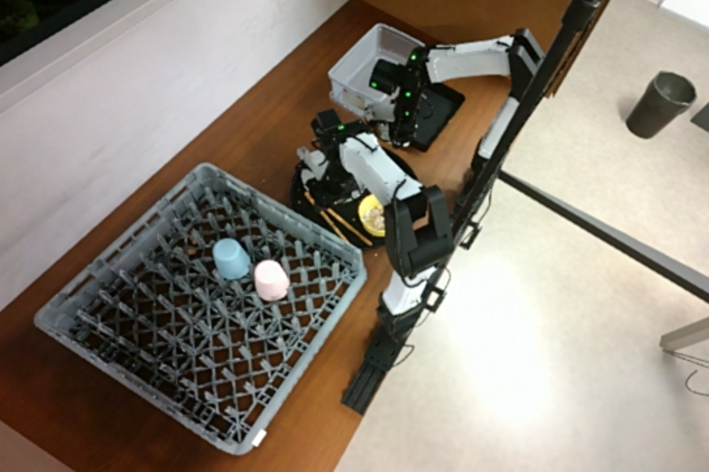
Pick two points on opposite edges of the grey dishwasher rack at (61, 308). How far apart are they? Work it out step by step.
Physical span ≈ 51.3 cm
Edges: (137, 393), (268, 197)
Span in pixels = √((268 - 137)² + (393 - 197)²) = 236 px
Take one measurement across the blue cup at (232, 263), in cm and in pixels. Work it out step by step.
Physical span ≈ 10.1 cm
Edges: (218, 241), (241, 276)
Span in pixels = √((241 - 218)² + (276 - 241)²) = 42 px
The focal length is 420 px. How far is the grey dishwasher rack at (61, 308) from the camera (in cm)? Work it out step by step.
Distance = focal length · physical span / span in pixels = 420 · 51.3 / 236 = 91.3 cm
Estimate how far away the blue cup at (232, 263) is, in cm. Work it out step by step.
Distance = focal length · physical span / span in pixels = 420 · 10.1 / 42 = 101.0 cm
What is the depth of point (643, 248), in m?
1.200
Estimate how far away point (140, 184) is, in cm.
110.2
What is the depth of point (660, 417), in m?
1.784
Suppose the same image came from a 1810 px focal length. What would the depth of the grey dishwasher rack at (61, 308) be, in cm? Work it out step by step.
Distance = focal length · physical span / span in pixels = 1810 · 51.3 / 236 = 393.4 cm
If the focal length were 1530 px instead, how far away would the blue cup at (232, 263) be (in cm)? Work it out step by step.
Distance = focal length · physical span / span in pixels = 1530 · 10.1 / 42 = 367.9 cm
